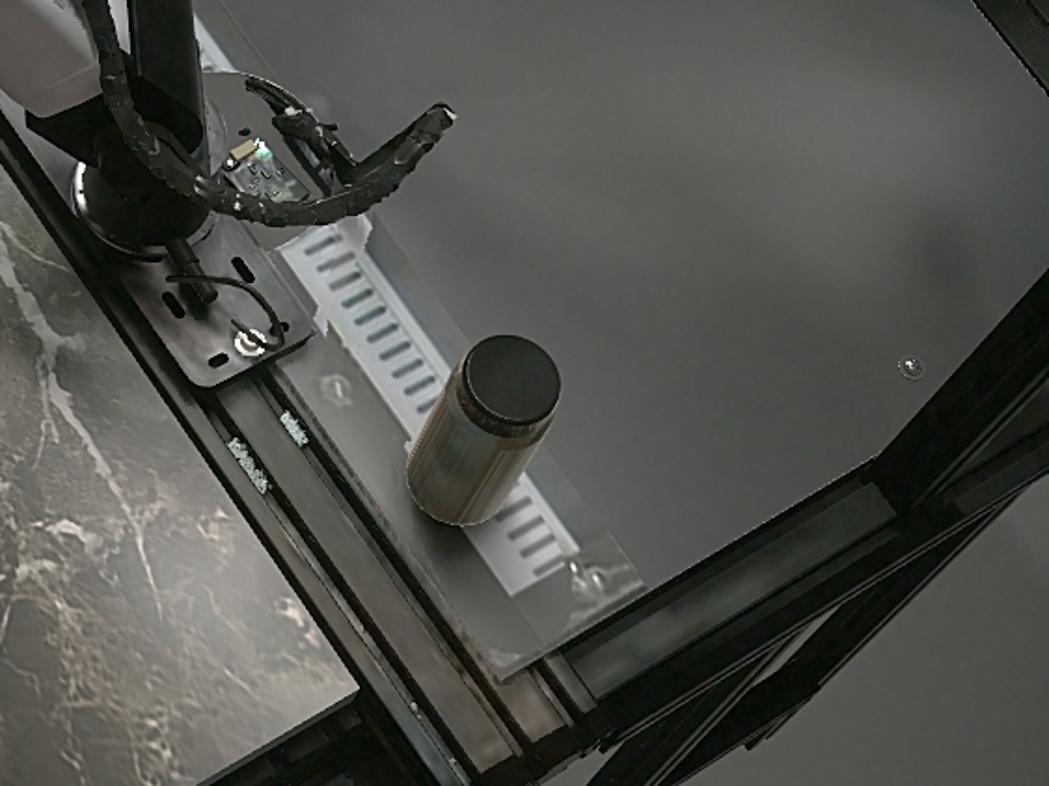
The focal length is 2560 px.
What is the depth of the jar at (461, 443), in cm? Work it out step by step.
Physical span ≈ 5.1 cm
Edge pixels: (425, 421), (519, 478)
Span in the image = √((519 − 425)² + (478 − 421)²) = 110 px
Depth = focal length × physical span / span in the image = 2560 × 5.1 / 110 = 118.7 cm
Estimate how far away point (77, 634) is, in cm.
115.0
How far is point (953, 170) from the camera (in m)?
1.368
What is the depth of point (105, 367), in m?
1.205
